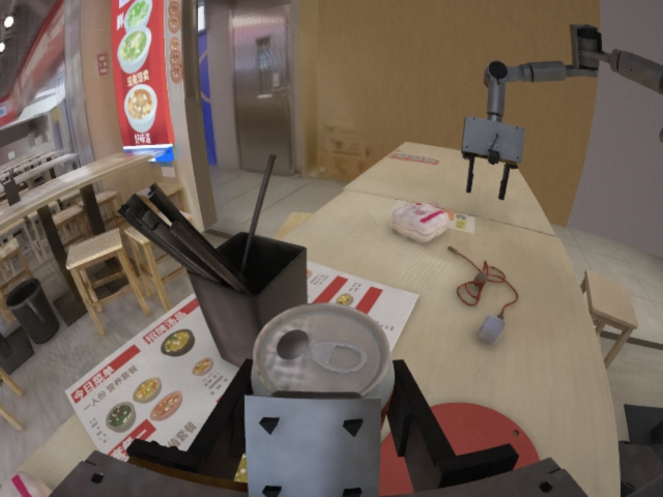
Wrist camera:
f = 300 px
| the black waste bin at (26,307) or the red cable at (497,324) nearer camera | the red cable |
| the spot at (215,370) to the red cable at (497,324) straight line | 353 millimetres |
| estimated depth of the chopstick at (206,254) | 191 millimetres |
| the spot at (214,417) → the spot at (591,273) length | 1474 millimetres |
